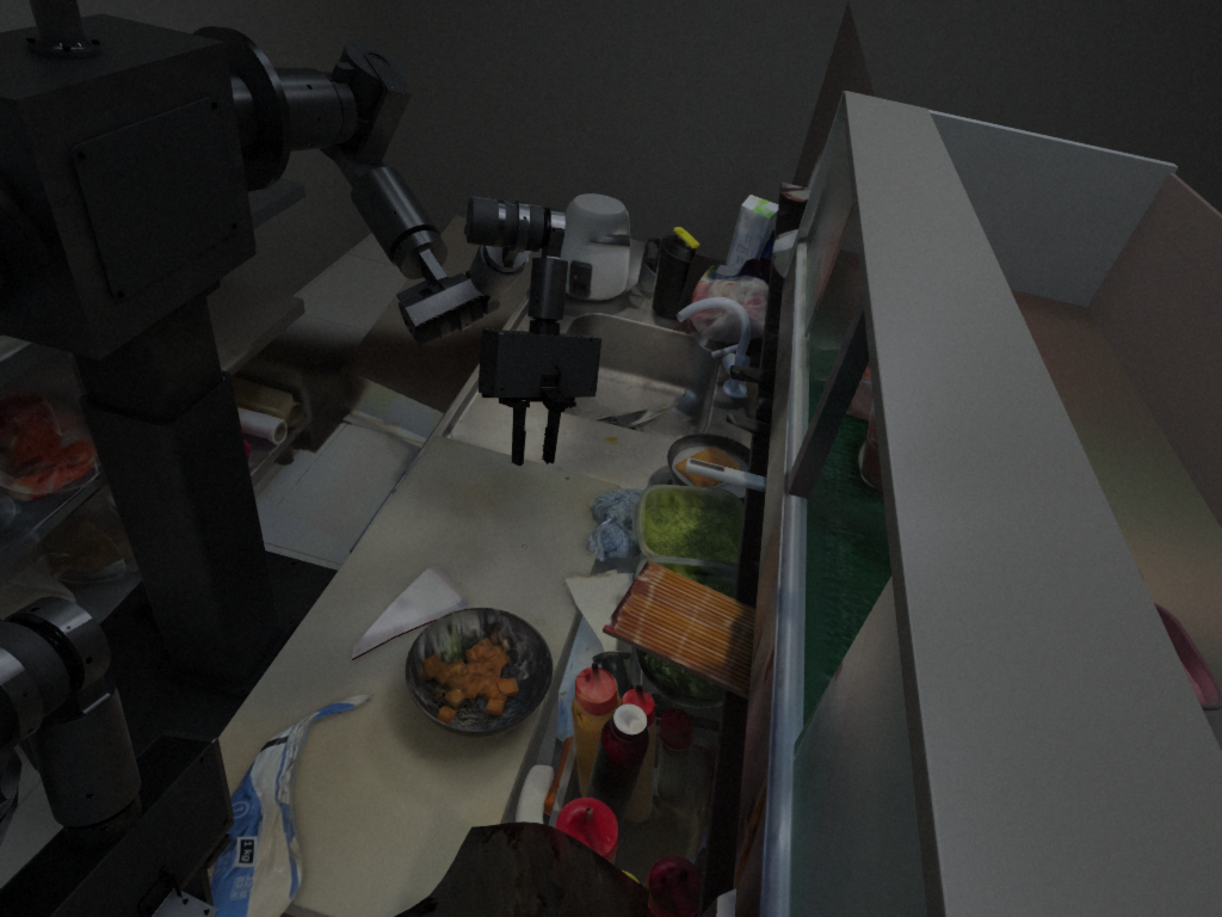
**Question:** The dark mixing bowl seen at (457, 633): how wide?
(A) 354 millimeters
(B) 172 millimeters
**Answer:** (B) 172 millimeters

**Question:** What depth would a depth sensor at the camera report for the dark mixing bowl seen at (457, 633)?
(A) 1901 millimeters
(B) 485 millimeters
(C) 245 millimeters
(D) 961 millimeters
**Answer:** (D) 961 millimeters

